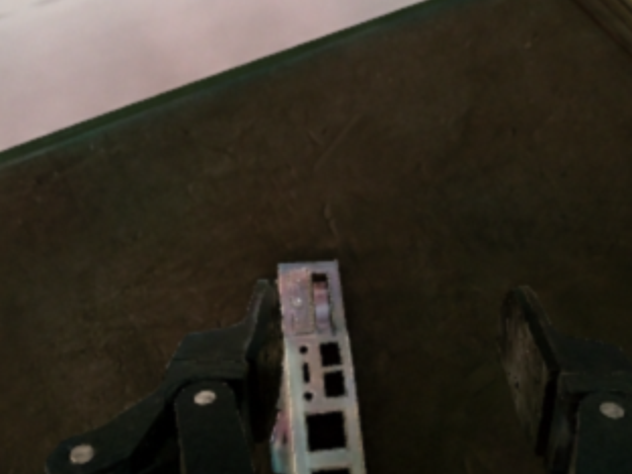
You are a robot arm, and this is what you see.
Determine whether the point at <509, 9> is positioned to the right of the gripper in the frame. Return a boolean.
True
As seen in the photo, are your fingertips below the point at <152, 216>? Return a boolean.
True
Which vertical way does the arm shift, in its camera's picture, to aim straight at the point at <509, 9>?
Up
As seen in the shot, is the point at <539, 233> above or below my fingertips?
Above
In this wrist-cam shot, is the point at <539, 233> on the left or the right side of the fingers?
Right
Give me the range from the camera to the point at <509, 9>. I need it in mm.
About 402 mm
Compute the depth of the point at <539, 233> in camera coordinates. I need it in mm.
About 330 mm
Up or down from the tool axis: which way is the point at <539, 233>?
Down
